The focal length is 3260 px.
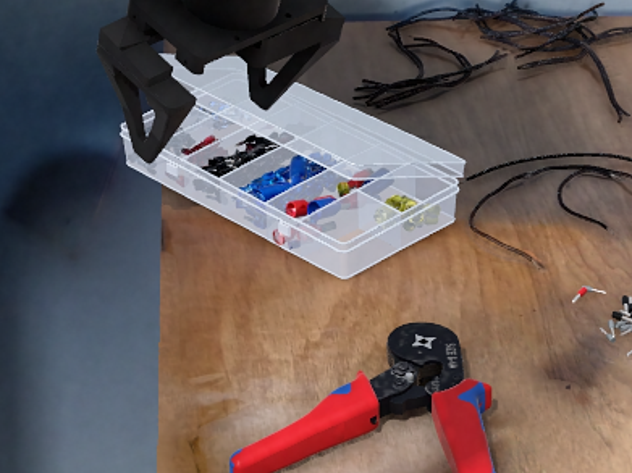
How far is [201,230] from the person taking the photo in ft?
6.486

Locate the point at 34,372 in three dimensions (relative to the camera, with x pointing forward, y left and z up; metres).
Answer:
(2.350, 0.202, -0.098)

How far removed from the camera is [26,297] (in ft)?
7.600

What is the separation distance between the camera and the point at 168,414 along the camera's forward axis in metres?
1.810

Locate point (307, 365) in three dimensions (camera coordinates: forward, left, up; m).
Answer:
(1.850, 0.005, -0.073)

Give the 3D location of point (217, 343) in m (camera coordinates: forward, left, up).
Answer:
(1.871, 0.057, -0.061)

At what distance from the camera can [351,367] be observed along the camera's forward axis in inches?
72.77

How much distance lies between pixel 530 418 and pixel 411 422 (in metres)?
0.066

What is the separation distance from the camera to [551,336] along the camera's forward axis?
6.147ft

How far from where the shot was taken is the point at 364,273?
193.3cm

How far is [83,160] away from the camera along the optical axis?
225.9 cm

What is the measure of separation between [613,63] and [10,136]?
0.419 meters

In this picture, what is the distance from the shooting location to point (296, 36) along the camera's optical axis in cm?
188.6

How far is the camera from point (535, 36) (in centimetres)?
218.6
